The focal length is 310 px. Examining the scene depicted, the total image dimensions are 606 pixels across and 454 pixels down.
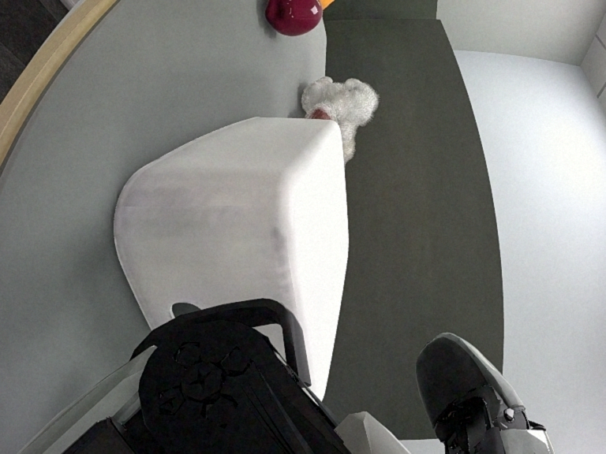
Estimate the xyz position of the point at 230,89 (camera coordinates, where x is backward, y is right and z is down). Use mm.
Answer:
(-274, -71, -135)

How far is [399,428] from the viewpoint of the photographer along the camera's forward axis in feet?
2.16

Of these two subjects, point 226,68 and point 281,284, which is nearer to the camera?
point 281,284

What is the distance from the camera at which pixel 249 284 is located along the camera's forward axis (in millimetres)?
140

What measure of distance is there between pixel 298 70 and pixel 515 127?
1612 millimetres

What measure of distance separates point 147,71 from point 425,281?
78.5cm

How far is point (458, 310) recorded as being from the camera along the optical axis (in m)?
0.72

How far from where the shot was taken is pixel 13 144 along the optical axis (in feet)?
0.27

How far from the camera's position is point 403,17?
3.823ft

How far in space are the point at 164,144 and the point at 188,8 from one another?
121mm

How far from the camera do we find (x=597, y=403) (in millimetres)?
853

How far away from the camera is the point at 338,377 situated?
2.433ft

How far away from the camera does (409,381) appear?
2.285 feet

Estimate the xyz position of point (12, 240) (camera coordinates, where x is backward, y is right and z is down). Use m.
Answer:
(-0.082, -0.114, 0.005)

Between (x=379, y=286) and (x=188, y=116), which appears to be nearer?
(x=188, y=116)

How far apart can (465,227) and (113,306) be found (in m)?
0.86

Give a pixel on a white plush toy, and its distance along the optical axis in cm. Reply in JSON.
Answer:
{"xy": [331, 98], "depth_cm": 51.9}

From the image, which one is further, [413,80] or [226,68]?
[413,80]
